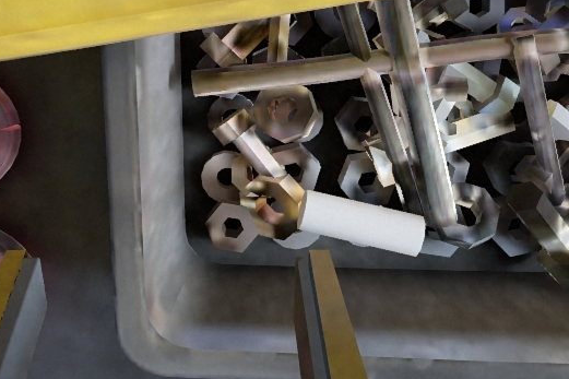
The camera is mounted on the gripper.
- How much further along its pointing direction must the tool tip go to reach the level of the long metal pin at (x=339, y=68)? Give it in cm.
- 7.3 centimetres
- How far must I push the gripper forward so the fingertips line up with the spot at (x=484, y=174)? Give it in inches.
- 3.1 inches
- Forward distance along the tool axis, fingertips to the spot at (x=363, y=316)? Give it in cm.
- 4.2 centimetres
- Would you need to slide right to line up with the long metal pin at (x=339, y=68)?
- yes
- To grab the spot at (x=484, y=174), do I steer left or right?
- right
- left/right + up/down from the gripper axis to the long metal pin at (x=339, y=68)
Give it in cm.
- right: 4.6 centimetres and up: 1.4 centimetres
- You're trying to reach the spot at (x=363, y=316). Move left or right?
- right
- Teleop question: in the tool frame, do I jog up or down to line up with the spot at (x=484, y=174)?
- down
